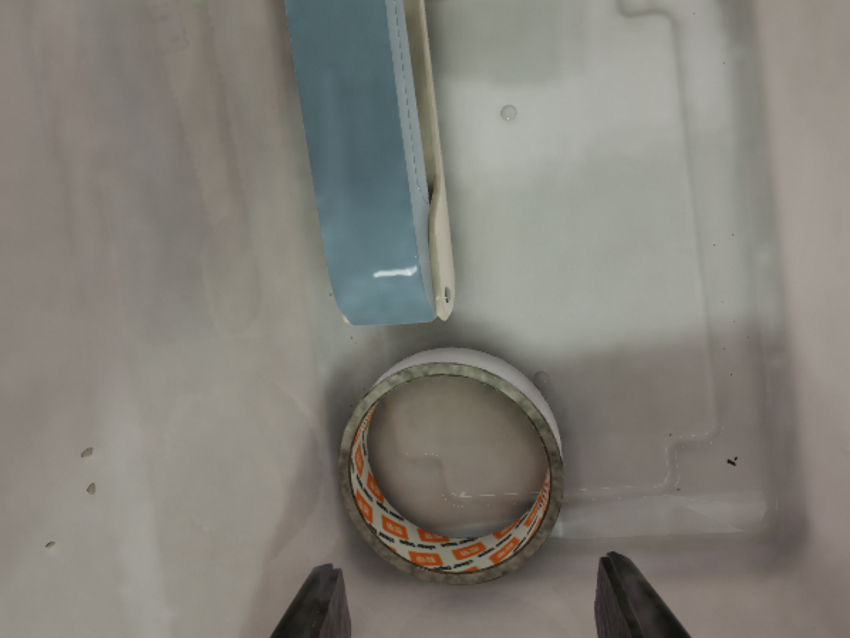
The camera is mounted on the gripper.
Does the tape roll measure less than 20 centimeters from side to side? Yes.
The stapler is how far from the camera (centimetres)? 19.9 centimeters.
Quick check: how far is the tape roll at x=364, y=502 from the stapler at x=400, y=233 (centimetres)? 12.2 centimeters.
